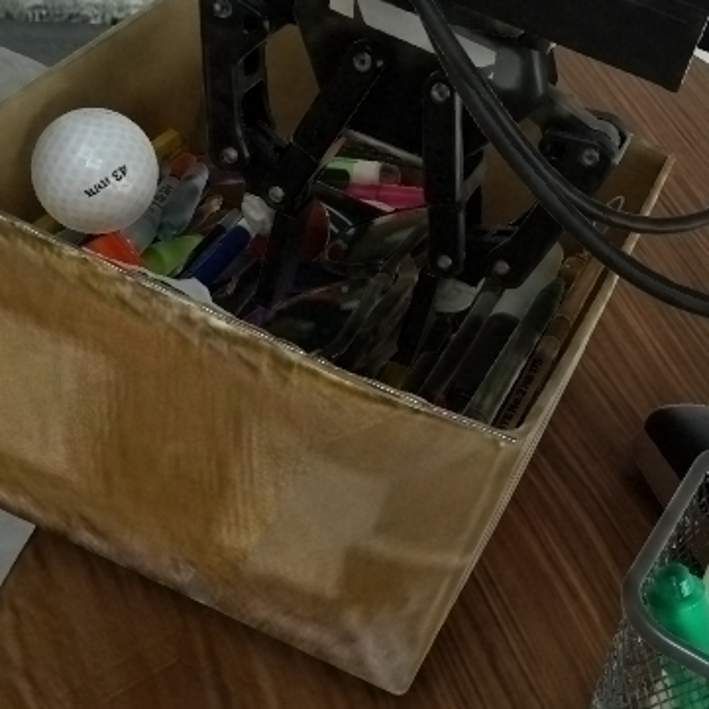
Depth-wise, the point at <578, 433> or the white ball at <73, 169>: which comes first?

Looks like the white ball at <73, 169>.

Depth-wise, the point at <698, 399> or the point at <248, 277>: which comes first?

Looks like the point at <248, 277>.

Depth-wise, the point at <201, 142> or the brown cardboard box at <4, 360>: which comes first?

Looks like the brown cardboard box at <4, 360>.

